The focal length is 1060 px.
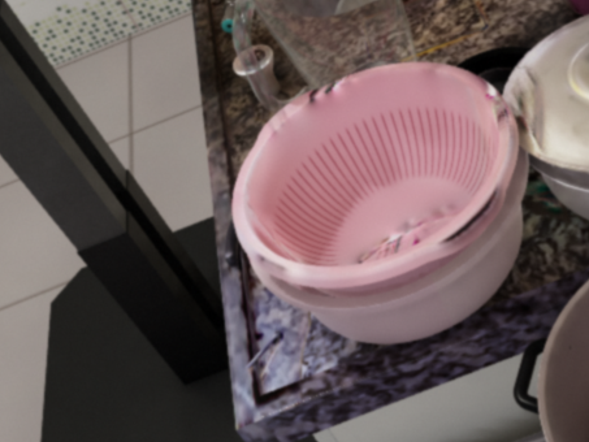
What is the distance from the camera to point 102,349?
194.1 cm

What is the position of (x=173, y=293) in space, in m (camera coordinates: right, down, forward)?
(-0.182, 0.108, 1.657)

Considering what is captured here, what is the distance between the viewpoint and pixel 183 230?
2068 millimetres

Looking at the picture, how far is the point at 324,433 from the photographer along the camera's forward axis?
0.896 metres

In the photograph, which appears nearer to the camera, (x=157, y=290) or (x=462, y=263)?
(x=462, y=263)

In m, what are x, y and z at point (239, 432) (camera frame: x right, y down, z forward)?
(-0.040, 0.160, 0.834)

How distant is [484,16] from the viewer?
1060mm

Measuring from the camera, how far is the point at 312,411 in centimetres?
83.0

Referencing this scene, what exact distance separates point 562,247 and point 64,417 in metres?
1.236

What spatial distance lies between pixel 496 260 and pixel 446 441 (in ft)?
0.690

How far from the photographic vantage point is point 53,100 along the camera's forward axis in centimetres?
150.3

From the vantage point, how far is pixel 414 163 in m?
0.907

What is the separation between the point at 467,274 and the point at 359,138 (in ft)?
0.625

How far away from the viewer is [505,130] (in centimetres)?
77.3

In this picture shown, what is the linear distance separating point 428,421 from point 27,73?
0.826 m
